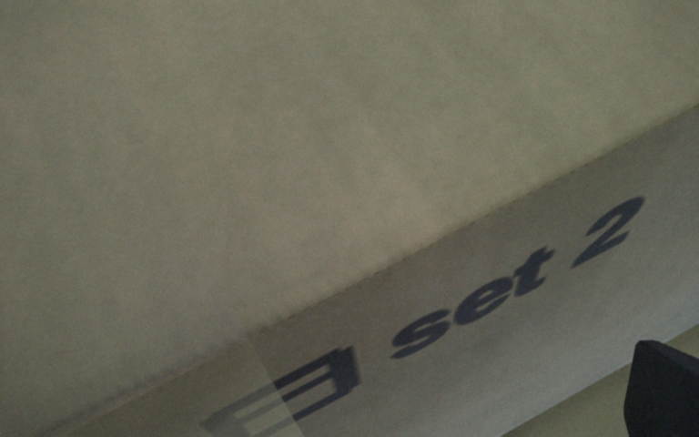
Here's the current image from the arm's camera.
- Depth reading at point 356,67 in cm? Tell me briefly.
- The distance between the lens and point 356,67 is 9.3 centimeters.
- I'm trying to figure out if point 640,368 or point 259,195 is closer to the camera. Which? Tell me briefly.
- Comparing how far point 640,368 and point 259,195 are from the camera, the nearer is point 259,195.
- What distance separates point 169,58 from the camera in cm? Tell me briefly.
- The camera sees point 169,58 at a depth of 9.5 centimeters.
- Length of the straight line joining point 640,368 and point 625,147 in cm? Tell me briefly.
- A string stretched from point 640,368 to point 625,147 would measure 4.2 centimeters.
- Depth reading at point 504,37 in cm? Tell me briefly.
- Along the camera's viewing axis, point 504,37 is 9.3 centimeters out.
